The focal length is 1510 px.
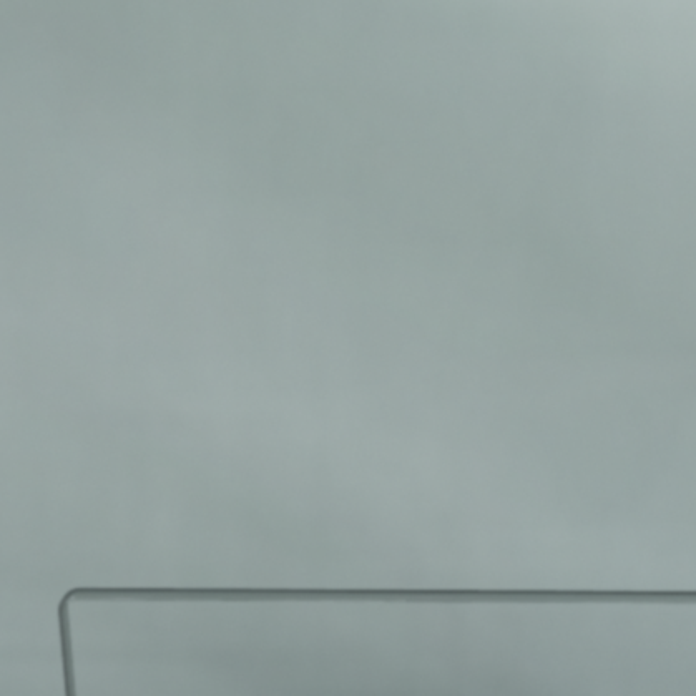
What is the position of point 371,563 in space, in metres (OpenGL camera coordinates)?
(0.002, -0.016, -0.113)

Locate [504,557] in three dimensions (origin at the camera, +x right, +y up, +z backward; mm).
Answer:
(12, -16, -112)

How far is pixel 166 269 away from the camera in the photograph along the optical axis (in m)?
0.108

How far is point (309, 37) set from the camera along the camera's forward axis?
10.3 cm

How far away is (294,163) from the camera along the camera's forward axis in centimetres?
10.5

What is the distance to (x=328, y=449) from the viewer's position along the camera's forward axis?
0.111 meters

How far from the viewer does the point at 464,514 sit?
11.1cm

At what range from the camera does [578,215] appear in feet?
0.344

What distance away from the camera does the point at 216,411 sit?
0.362ft

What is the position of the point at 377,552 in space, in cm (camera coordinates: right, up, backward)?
(0.2, -1.5, -11.2)

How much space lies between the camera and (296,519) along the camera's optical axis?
0.112m

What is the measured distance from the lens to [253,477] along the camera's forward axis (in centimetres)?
11.2
